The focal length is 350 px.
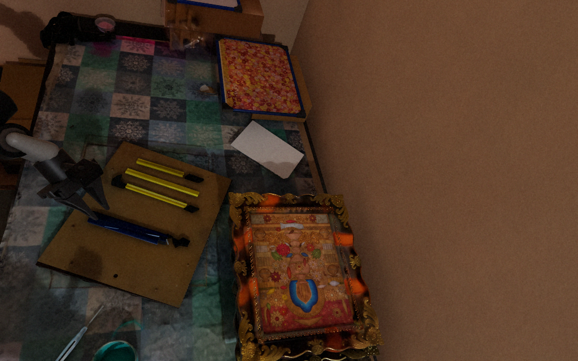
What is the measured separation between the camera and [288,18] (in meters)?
1.350

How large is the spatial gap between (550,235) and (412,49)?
454mm

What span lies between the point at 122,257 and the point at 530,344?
0.736 meters

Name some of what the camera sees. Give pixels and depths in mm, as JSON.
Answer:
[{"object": "white card sheet", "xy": [257, 135], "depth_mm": 1053}, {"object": "dark blue bar", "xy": [100, 216], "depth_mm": 763}]

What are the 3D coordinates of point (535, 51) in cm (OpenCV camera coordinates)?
(34.8, -18.2, 49.5)

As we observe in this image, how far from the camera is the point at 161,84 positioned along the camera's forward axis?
107.1 centimetres

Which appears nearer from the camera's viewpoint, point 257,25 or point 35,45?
point 257,25

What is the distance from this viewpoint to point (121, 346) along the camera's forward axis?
0.663m

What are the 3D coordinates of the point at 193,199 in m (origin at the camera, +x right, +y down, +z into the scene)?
(-0.236, 0.047, 0.866)

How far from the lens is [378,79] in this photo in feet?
2.828

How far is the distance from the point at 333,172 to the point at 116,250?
2.062ft

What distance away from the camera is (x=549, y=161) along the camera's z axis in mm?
474

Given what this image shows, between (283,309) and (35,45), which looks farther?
(35,45)

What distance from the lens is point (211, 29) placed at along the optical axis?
112.5 cm

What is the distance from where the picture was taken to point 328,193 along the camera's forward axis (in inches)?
43.63

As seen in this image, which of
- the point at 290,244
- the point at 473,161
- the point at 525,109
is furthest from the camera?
the point at 290,244

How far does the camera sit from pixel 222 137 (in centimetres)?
102.7

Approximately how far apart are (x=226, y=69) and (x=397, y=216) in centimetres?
66.3
